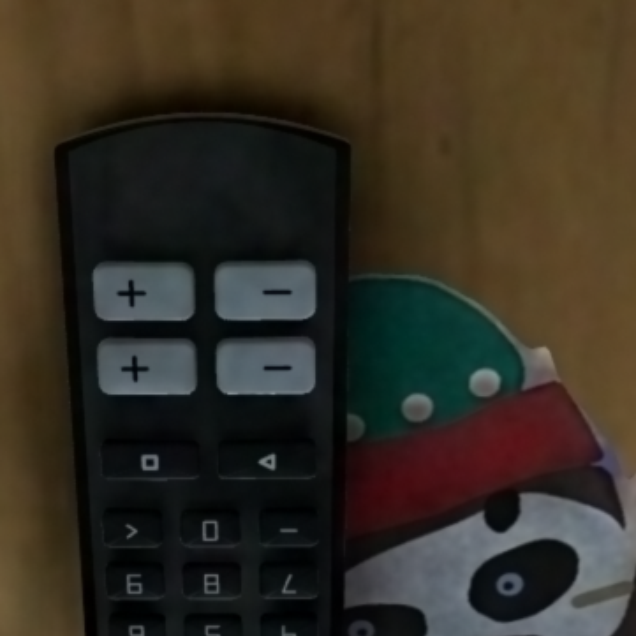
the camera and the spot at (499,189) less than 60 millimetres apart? no
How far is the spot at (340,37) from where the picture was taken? roughly 141 millimetres
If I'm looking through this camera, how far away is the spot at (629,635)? roughly 175 millimetres
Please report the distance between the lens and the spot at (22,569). roughly 166 millimetres
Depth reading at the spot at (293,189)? roughly 133 millimetres
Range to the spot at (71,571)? roughly 167 millimetres
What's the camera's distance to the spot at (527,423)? roughly 161 millimetres
